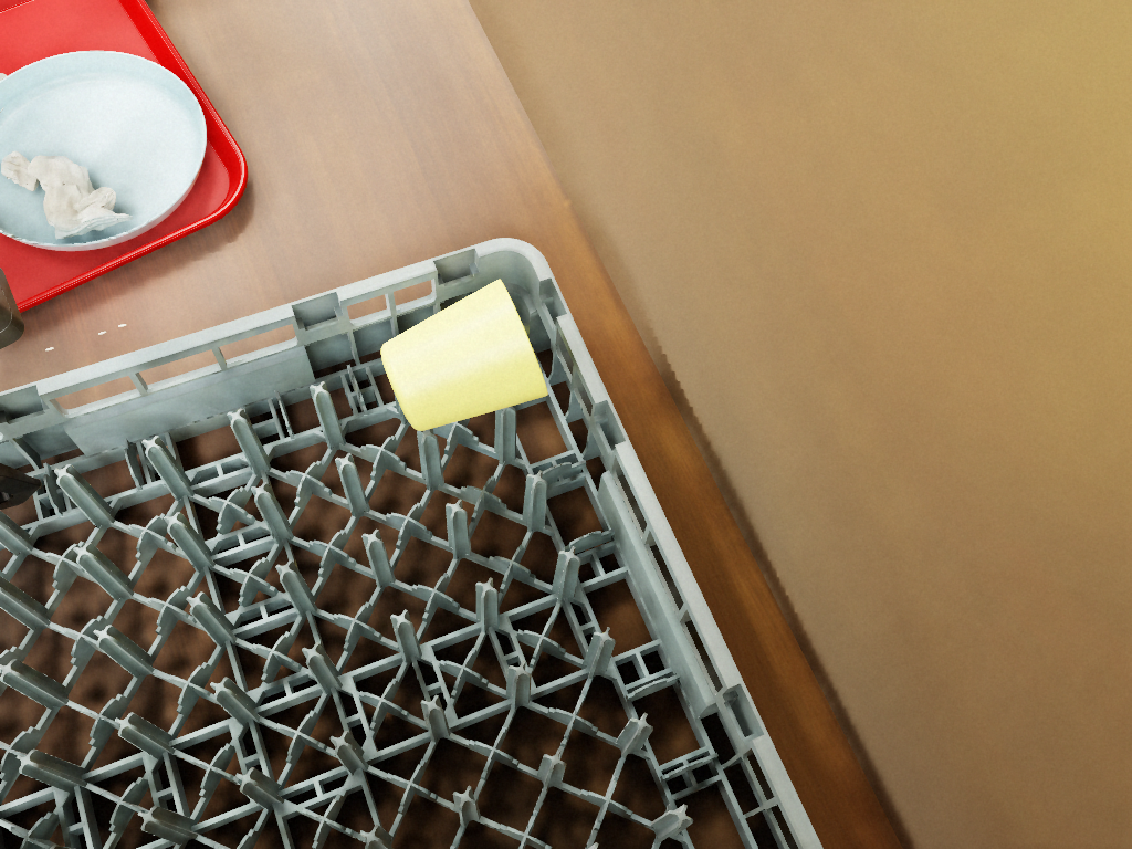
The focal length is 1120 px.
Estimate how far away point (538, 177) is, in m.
0.892
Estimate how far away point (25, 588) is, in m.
0.729
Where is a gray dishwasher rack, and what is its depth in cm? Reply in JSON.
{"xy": [102, 440], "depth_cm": 74.0}
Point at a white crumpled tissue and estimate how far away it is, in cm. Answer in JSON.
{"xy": [63, 196], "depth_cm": 83.1}
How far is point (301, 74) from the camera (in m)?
0.922
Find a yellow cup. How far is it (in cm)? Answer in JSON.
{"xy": [495, 374], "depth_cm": 65.0}
